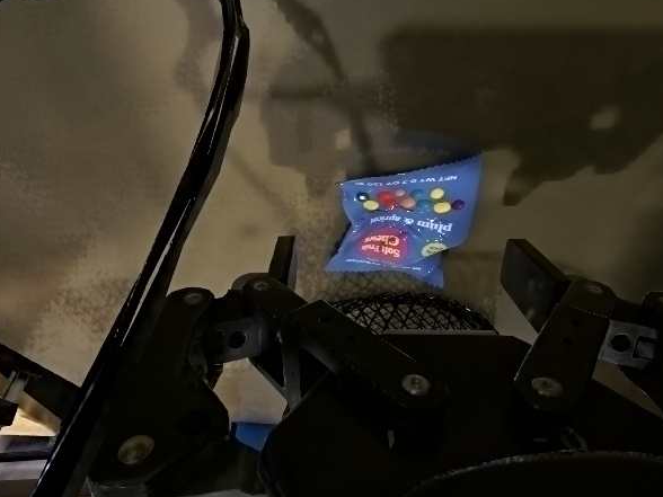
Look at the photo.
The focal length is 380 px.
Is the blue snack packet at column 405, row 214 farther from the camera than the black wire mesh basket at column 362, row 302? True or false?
False
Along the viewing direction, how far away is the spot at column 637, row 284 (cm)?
23.6 cm
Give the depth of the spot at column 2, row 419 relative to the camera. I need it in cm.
54.8 cm
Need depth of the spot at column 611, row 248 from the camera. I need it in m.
0.212 m
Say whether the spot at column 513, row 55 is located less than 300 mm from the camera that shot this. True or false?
True
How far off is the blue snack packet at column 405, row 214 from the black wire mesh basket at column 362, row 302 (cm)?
8.9 cm
